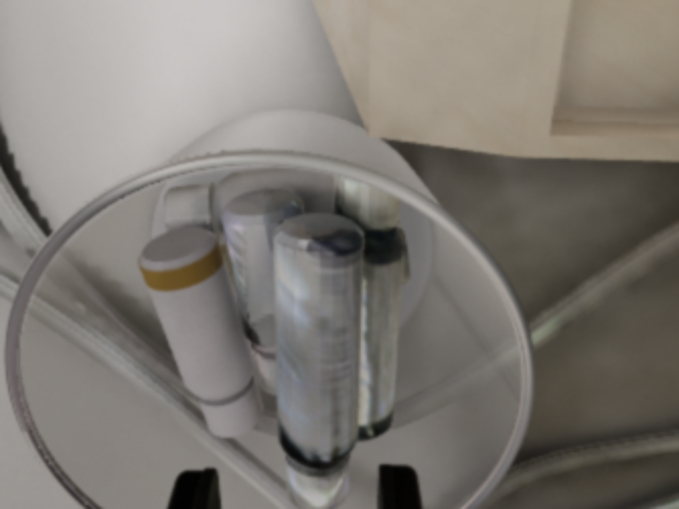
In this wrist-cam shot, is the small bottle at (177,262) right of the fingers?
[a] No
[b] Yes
[a]
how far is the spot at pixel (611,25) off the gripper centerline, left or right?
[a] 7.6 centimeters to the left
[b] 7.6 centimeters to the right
[b]
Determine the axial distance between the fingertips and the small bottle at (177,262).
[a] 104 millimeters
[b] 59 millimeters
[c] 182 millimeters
[b]
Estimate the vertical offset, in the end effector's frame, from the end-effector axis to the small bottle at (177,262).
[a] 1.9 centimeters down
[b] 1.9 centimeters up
[b]
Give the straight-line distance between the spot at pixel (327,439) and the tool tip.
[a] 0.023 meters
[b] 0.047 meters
[b]
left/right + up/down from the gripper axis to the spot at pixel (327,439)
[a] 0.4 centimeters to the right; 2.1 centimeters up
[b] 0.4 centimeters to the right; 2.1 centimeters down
[b]
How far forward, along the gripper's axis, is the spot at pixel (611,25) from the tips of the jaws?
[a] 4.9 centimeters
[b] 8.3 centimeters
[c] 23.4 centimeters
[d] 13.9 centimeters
[b]
